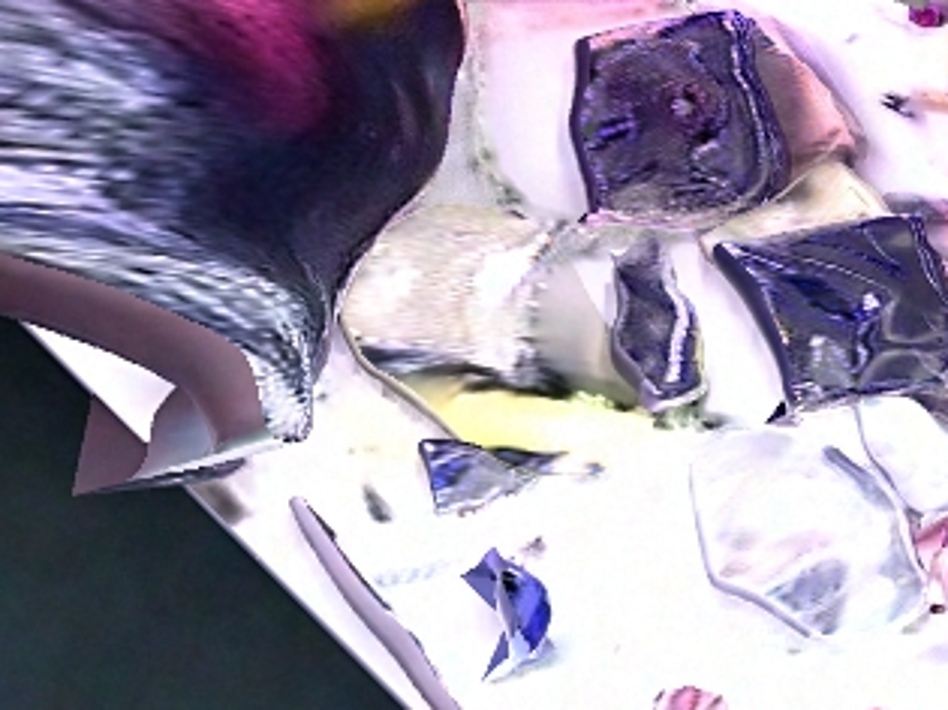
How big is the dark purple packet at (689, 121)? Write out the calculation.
Real span ≈ 21.9 cm
Opposite edges: (572, 150), (771, 102)
Span in pixels = √((771 - 572)² + (150 - 102)²) = 205 px
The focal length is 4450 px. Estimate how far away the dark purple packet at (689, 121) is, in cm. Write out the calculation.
Distance from the camera = focal length × real span / span in pixels = 4450 × 21.9 / 205 = 475.4 cm
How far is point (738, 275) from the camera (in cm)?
460.9
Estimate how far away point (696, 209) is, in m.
4.686
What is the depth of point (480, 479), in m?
4.575
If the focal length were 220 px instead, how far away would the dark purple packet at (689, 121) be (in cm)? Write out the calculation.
Distance from the camera = focal length × real span / span in pixels = 220 × 21.9 / 205 = 23.5 cm
